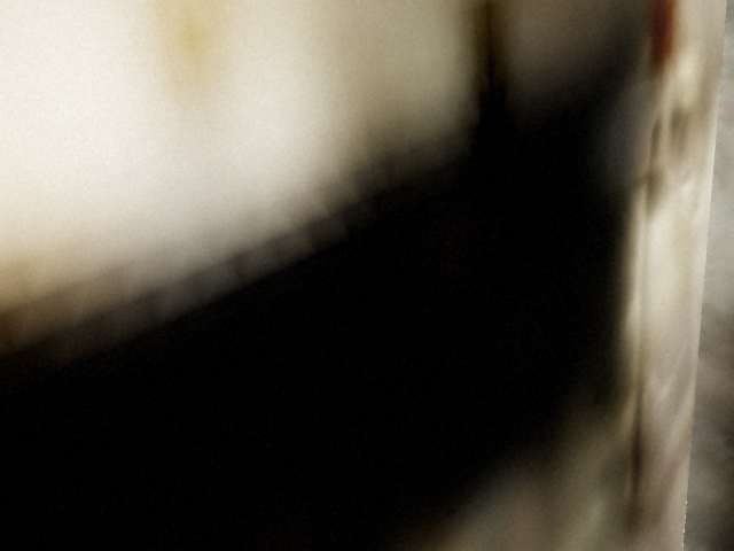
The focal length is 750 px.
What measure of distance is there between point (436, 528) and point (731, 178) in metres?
0.731

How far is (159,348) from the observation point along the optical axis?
21.57 inches

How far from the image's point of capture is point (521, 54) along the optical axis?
2.525 feet

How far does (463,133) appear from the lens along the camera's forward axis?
734 mm

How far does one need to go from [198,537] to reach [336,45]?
0.416 meters

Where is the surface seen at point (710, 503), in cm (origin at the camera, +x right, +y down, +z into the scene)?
(65.8, 43.6, 143.2)

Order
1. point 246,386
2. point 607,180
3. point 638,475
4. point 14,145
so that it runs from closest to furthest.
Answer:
point 14,145 → point 246,386 → point 607,180 → point 638,475

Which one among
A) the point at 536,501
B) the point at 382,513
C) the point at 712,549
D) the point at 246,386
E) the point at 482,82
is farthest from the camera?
the point at 712,549

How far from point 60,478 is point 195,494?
11.9 centimetres

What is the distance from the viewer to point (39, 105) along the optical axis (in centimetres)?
45.0

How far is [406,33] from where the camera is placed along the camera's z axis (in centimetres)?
64.9

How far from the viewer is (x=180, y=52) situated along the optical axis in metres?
0.506

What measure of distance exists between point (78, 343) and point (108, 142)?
5.34 inches

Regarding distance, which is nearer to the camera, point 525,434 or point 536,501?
point 525,434

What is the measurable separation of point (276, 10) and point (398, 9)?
0.130 meters

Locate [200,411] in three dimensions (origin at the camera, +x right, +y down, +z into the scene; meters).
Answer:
(-0.131, 0.107, 0.587)

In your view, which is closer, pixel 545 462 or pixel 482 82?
pixel 482 82

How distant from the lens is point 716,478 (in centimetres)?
140.1

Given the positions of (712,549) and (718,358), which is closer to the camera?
(718,358)

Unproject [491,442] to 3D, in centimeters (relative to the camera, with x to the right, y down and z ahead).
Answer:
(15.1, 20.2, 90.4)

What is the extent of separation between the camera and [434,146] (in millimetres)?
708

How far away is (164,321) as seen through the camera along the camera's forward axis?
0.545 meters

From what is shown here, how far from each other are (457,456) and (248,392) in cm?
33.4
